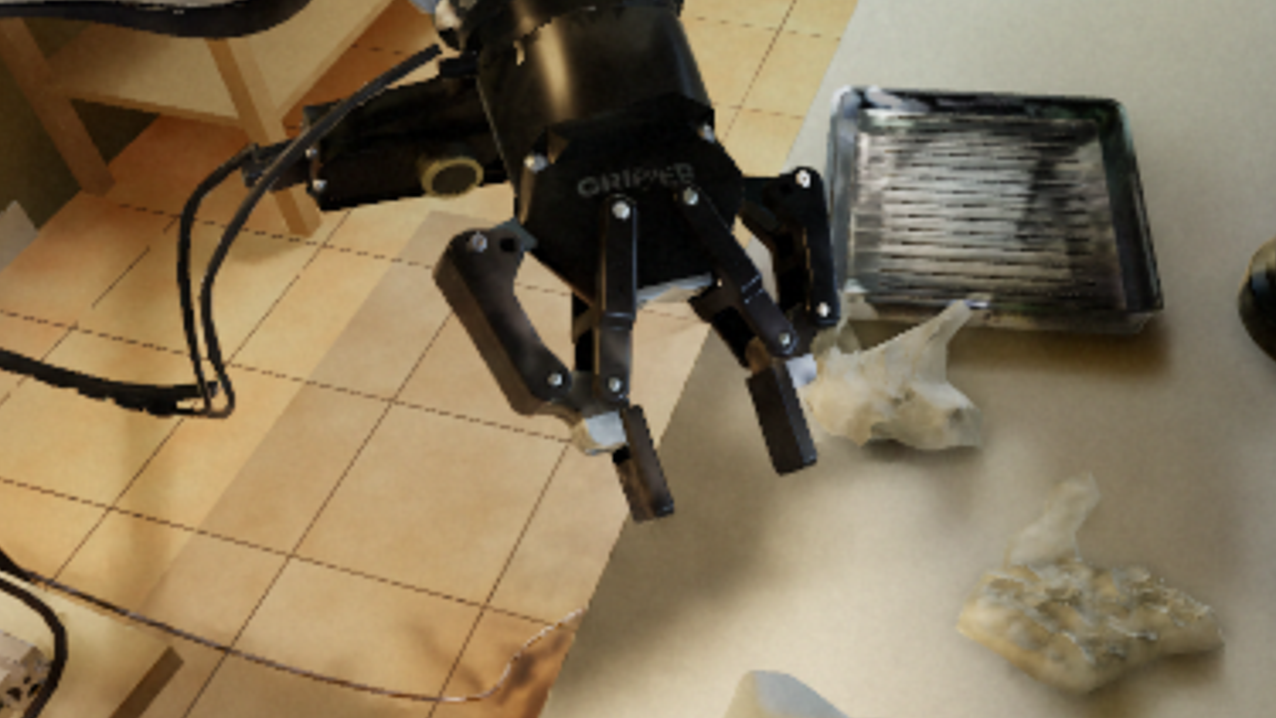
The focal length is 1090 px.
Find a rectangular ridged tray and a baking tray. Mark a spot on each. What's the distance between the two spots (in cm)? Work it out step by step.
Rectangular ridged tray: pixel (1049, 202), depth ≈ 90.7 cm
Baking tray: pixel (1087, 321), depth ≈ 82.3 cm
Offset across the image ≈ 10.9 cm
Depth offset = 90.7 − 82.3 = 8.4 cm
Straight-line distance = √(offset across the image² + depth offset²) = √(10.9² + 8.4²) = 13.8 cm
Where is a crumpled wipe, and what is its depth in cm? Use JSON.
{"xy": [1104, 610], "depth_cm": 66.6}
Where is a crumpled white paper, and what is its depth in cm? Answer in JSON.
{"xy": [896, 393], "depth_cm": 76.8}
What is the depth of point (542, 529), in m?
1.854
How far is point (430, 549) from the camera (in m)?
1.831
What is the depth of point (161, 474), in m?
1.941
